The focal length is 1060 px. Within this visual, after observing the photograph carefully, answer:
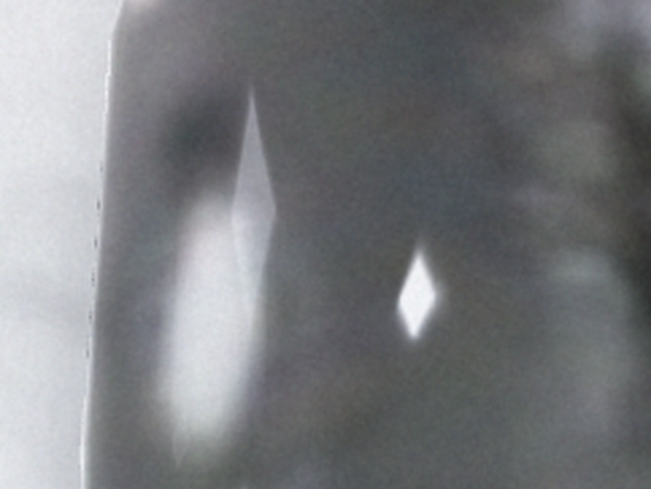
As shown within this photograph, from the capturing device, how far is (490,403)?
7.9cm

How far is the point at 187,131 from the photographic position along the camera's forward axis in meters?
0.090

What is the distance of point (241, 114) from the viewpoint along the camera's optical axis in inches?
3.46

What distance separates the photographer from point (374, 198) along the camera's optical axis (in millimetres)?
83

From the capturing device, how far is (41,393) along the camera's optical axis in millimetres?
110

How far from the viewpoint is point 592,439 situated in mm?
78

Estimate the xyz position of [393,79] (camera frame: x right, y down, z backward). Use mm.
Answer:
(6, -13, -86)

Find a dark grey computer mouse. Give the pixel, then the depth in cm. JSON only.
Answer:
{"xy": [441, 195], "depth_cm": 8.3}

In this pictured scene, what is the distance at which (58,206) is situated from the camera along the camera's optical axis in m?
0.115

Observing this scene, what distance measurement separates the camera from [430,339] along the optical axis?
8.0 cm
